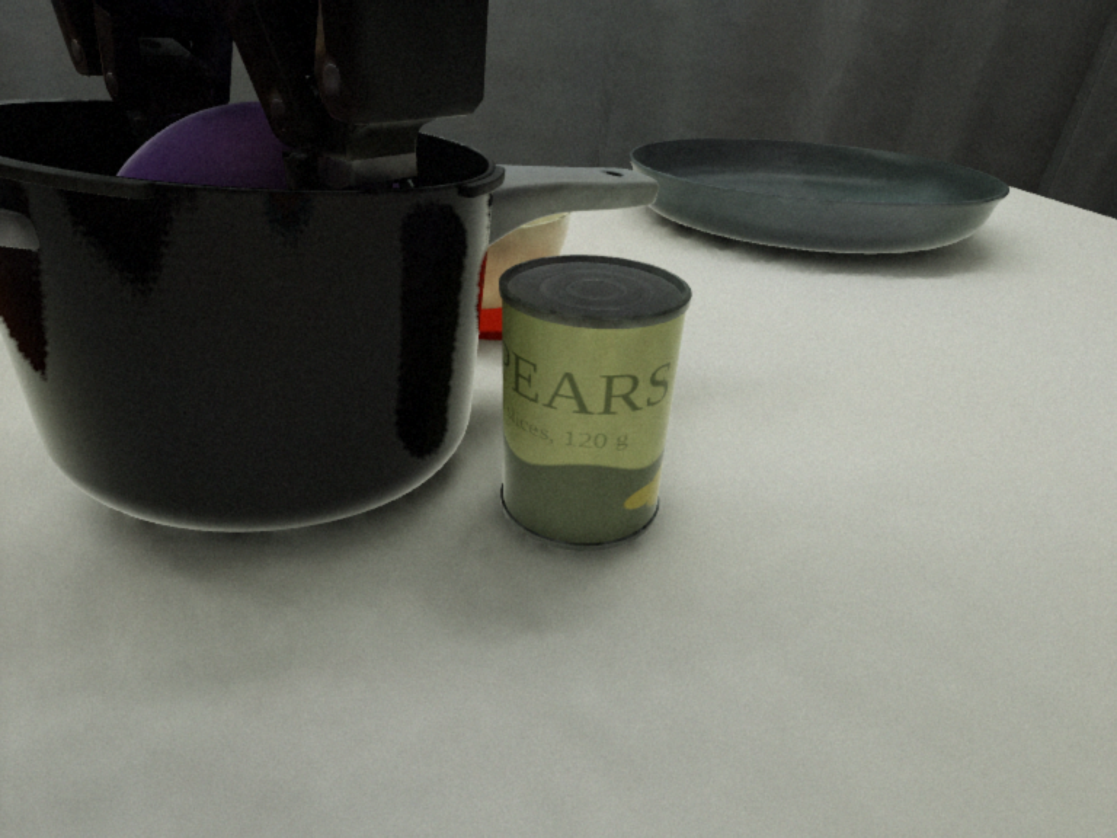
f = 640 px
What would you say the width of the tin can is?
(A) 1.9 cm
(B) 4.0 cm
(B) 4.0 cm
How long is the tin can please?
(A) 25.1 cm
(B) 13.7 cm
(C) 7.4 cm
(C) 7.4 cm
